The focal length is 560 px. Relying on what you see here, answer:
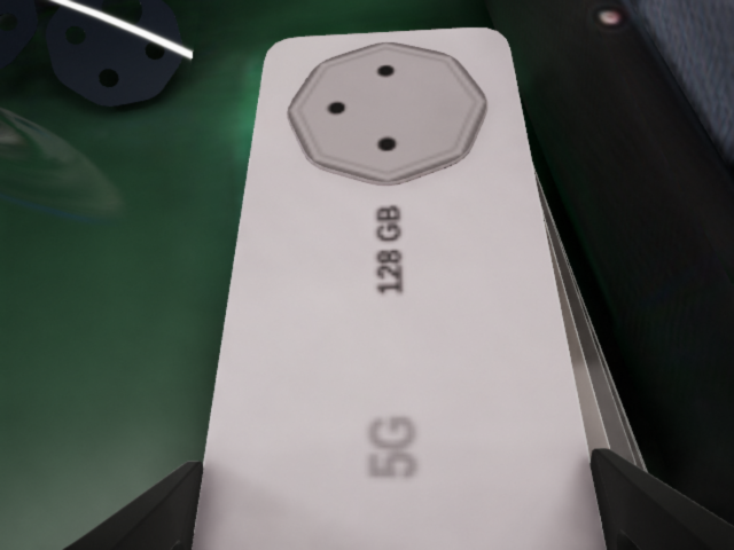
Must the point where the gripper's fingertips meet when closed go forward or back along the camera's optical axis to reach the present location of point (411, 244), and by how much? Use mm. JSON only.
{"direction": "forward", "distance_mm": 25}

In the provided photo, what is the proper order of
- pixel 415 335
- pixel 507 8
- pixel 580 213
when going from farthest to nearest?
1. pixel 507 8
2. pixel 580 213
3. pixel 415 335

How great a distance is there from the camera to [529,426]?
11.1 centimetres

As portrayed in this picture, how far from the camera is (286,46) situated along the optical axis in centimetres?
17.8

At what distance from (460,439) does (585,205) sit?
9.9 centimetres

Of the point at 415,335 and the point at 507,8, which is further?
the point at 507,8

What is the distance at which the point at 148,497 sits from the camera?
93 mm

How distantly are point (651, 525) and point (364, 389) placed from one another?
57mm

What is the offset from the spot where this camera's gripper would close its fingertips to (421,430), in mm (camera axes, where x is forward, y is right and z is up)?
(2, 6, 10)

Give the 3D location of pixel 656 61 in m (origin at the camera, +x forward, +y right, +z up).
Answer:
(0.153, 0.079, 0.058)

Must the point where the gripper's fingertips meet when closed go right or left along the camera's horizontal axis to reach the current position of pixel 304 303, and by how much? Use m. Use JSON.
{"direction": "left", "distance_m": 0.020}

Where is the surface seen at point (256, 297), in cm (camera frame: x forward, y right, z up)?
(13.1, -2.6, -0.5)

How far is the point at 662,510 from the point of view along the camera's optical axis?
0.261ft

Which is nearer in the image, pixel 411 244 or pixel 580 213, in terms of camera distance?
pixel 411 244

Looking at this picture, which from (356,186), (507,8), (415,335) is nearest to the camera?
(415,335)

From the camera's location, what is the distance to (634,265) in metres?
0.154

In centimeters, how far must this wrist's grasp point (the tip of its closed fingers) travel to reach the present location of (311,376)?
2.7

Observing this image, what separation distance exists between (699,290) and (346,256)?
3.24 inches

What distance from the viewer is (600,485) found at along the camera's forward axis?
4.01 inches

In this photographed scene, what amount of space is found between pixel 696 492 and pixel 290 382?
0.340 ft

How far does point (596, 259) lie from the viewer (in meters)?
0.173

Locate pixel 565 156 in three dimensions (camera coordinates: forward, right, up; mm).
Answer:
(186, 66, 39)

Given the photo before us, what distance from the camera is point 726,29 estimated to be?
0.421 ft

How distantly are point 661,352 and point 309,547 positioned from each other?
0.102 meters

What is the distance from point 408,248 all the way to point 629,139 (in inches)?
2.72

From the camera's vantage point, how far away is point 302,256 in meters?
0.136

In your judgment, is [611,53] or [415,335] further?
[611,53]
